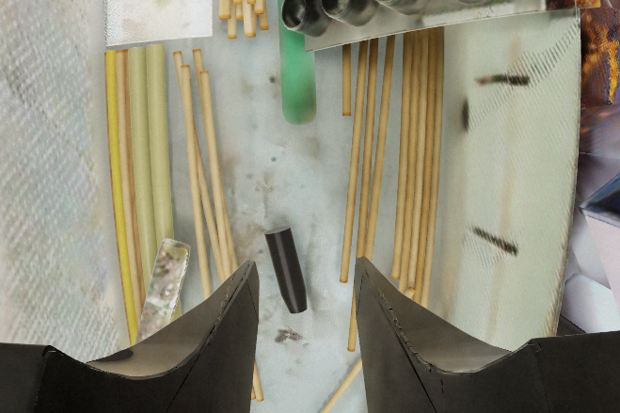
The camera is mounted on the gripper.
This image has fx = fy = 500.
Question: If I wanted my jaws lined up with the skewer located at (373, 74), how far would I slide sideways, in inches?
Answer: right: 1.0

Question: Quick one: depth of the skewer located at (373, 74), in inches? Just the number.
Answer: 7.0

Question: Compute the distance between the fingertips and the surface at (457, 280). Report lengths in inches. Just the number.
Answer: 2.8

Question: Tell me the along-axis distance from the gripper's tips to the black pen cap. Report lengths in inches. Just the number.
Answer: 0.9

